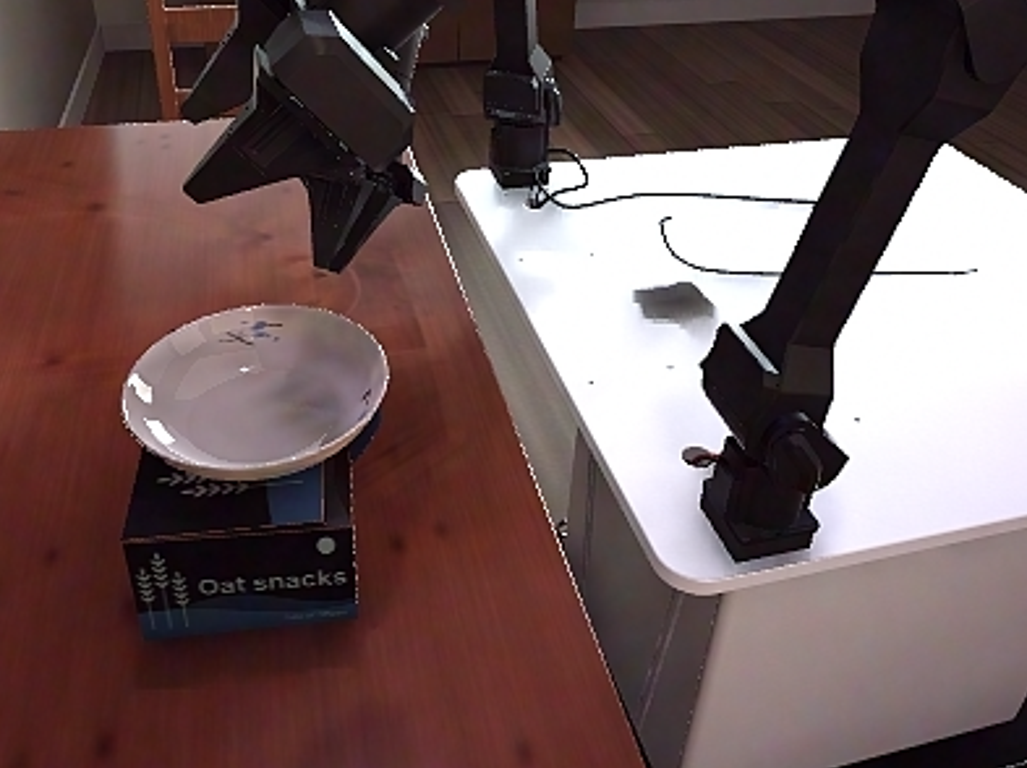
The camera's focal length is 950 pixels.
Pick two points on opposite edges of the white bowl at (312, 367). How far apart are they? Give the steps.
Actual size ≈ 17.4 cm
Edges: (122, 393), (383, 393)
Size in the image = 383 − 122 = 261 px
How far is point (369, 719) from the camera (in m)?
0.578
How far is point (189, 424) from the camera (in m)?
0.656
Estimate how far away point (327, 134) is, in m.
0.381
